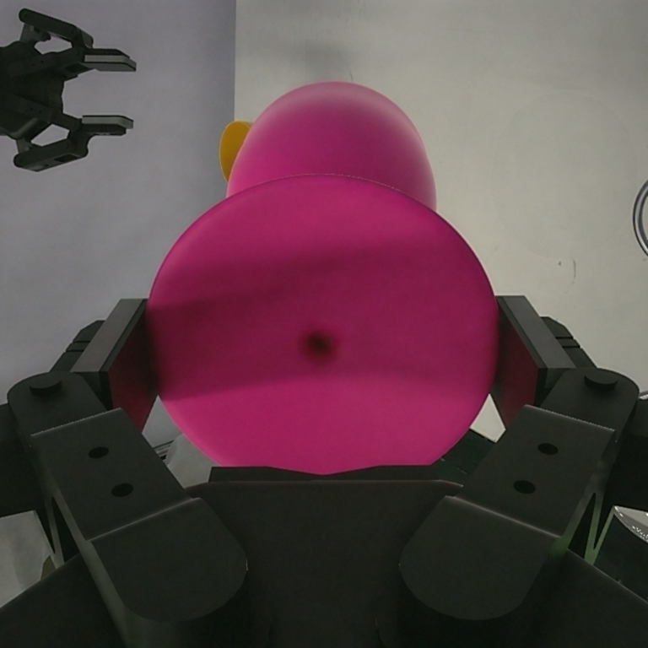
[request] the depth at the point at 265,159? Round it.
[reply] 22 centimeters, roughly.
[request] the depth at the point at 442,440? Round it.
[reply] Estimated at 15 centimeters.
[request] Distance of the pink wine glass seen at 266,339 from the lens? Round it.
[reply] That's 15 centimeters.
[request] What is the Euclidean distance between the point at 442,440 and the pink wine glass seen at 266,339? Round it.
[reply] ~5 centimeters
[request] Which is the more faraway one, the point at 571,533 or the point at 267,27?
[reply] The point at 267,27.
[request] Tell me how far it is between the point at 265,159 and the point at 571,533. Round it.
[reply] Straight line: 17 centimeters.
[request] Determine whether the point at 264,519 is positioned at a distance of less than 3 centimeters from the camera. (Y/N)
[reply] N
